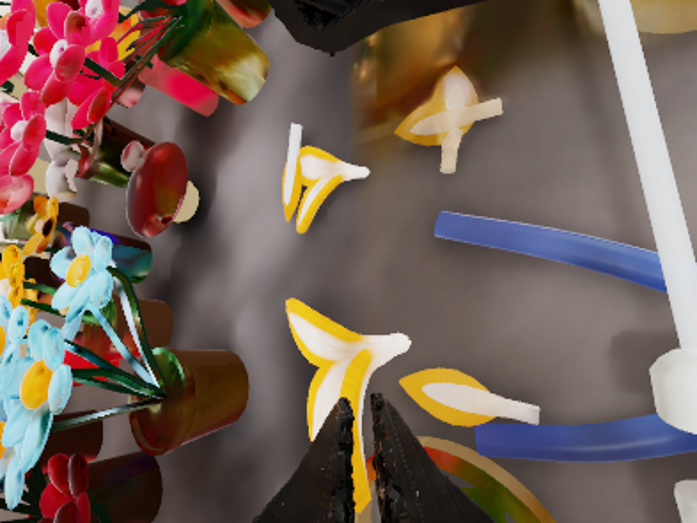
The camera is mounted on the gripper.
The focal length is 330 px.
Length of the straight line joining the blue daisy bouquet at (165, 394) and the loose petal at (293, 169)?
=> 140 millimeters
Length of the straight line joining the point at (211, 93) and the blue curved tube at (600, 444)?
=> 310 millimeters
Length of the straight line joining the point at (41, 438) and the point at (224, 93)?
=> 219 millimeters
